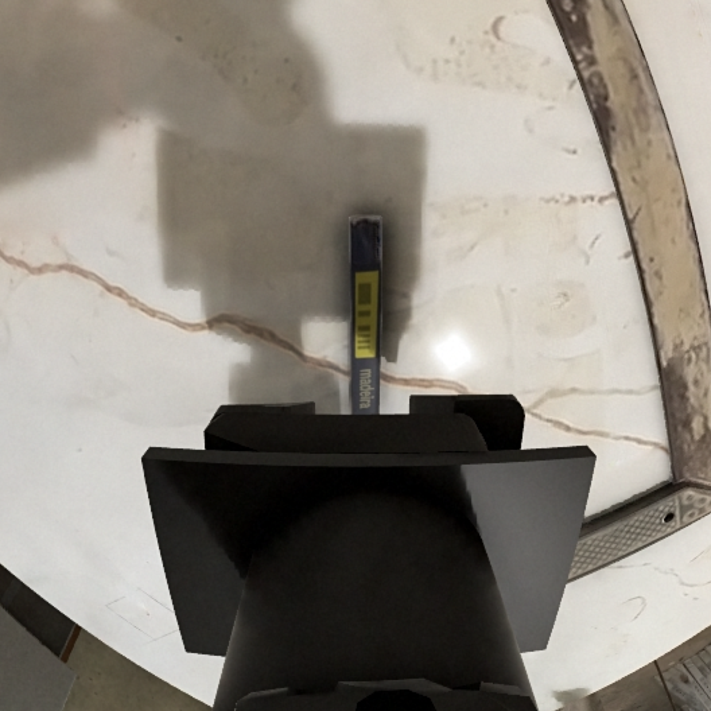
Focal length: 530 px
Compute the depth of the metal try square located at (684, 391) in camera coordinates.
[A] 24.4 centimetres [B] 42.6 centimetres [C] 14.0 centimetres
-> A
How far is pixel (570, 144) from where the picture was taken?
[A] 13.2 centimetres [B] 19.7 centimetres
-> B
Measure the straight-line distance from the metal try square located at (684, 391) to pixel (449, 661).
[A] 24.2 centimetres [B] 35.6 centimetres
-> A
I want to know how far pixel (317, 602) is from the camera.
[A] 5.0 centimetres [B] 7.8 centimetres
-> B
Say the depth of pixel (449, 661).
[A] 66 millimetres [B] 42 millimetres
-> A
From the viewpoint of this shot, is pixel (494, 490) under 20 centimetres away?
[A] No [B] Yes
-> B
